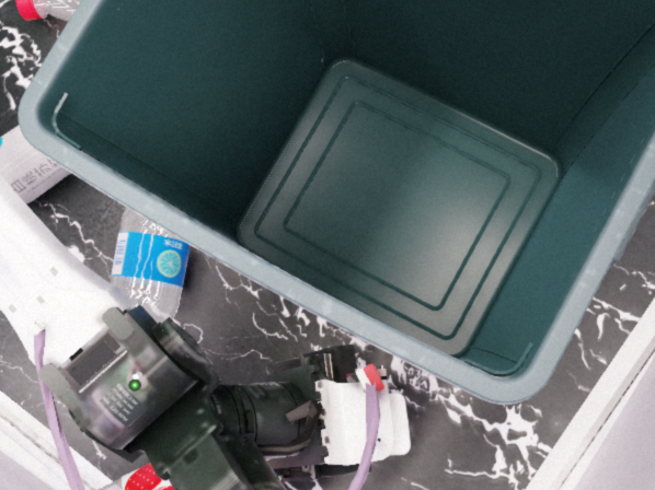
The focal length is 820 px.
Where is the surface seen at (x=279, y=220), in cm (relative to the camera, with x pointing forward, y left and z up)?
(77.8, 4.5, 2.3)

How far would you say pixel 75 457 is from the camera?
0.775 m

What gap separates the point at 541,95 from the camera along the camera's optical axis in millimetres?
662

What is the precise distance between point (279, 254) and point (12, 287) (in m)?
0.307

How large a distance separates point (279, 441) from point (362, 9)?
358mm

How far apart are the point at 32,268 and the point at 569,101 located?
415mm

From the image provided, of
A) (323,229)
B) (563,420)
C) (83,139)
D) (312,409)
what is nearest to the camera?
(83,139)

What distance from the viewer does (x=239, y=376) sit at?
0.757m

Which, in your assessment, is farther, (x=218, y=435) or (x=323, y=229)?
(x=323, y=229)

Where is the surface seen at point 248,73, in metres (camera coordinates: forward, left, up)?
(0.641, 0.062, 0.134)

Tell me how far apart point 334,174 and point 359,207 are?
0.040 meters

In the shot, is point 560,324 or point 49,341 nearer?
point 560,324

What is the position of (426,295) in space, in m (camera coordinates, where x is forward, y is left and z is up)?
(0.748, -0.090, -0.046)

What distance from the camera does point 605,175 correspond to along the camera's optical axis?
0.465 meters

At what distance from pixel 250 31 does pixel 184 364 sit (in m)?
0.253

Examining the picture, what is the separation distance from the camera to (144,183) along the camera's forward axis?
1.847 feet

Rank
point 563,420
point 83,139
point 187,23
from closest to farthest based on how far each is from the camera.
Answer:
point 83,139, point 187,23, point 563,420

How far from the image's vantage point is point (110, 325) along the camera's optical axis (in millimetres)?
506

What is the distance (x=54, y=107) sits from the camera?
456 millimetres

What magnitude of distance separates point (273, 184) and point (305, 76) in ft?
0.350

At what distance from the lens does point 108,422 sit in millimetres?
509

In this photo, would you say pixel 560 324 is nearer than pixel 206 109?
Yes

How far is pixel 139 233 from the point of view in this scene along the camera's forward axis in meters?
0.725
